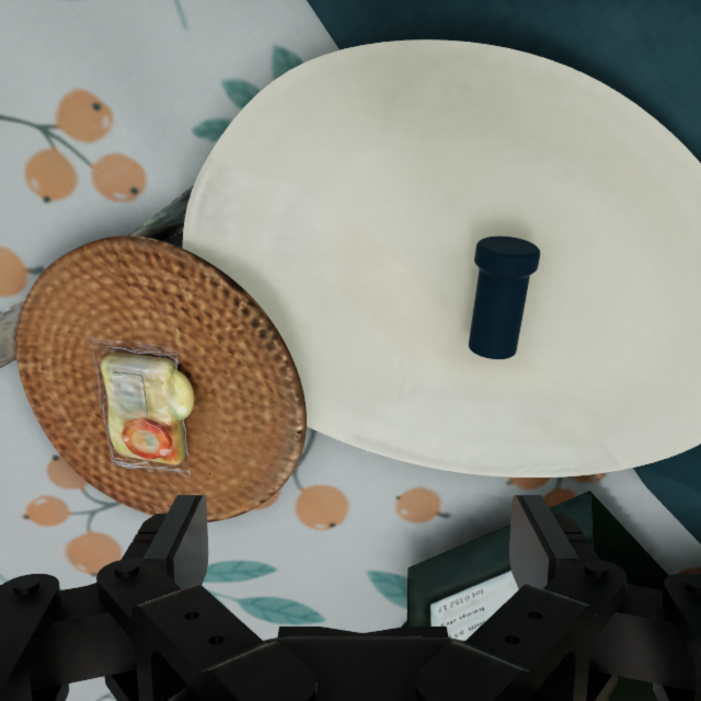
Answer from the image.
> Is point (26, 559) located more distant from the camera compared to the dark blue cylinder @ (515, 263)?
yes
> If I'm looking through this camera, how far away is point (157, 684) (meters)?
roughly 0.136 meters
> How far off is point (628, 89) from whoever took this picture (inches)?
roughly 12.1 inches
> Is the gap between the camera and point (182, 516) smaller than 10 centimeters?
no
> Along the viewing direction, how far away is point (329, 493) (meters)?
roughly 0.389 meters
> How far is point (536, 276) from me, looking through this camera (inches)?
roughly 13.3 inches
